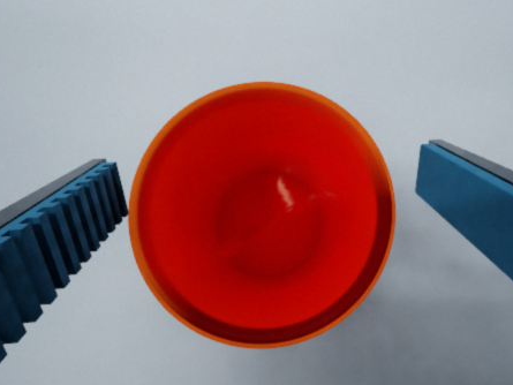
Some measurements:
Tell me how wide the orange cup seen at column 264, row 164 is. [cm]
Just about 6.8 cm.
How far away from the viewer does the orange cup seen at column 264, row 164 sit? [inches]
Maybe 5.6 in.
